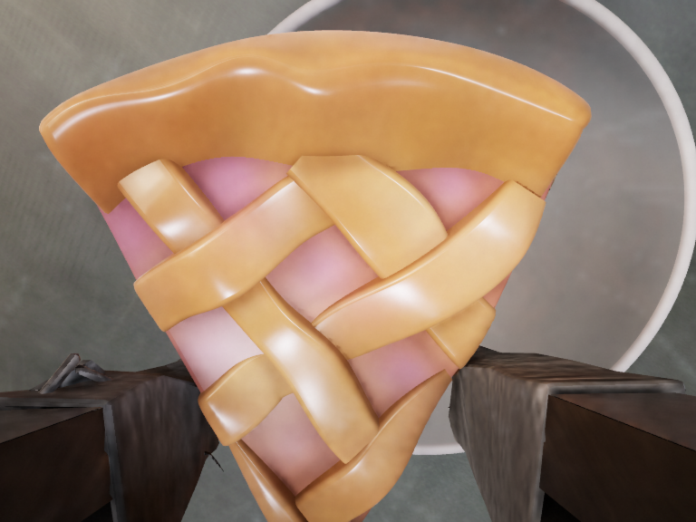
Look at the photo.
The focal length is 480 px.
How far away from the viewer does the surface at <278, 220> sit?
About 53 millimeters from the camera.
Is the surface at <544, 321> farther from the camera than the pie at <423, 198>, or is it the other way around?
The surface at <544, 321> is the farther one.
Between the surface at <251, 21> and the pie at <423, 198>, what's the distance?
Approximately 186 millimeters.
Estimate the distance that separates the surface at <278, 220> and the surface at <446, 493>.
Close to 273 millimeters.
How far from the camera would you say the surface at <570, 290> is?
Its depth is about 160 millimeters.
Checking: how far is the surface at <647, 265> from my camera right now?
That's 131 millimeters.
